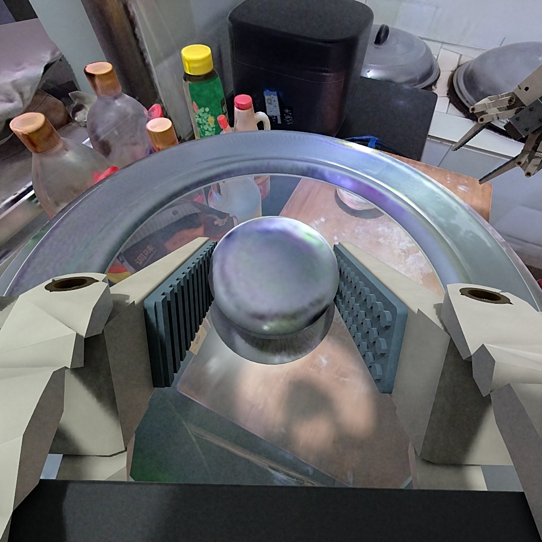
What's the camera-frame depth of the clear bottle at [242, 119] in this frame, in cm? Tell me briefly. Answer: That's 44.2 centimeters.
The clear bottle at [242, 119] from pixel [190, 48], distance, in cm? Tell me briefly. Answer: About 17.4 centimeters apart.
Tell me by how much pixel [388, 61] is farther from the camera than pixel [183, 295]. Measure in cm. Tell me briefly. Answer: The gap is 92.3 centimeters.
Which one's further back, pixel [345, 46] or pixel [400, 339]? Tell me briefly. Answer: Pixel [345, 46] sits farther back.
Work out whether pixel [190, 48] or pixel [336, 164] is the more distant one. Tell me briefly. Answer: My answer is pixel [190, 48].
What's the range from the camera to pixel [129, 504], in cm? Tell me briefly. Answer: Pixel [129, 504] sits about 1.7 centimeters away.
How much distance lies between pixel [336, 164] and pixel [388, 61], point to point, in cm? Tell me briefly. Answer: 113.8 centimeters or so.
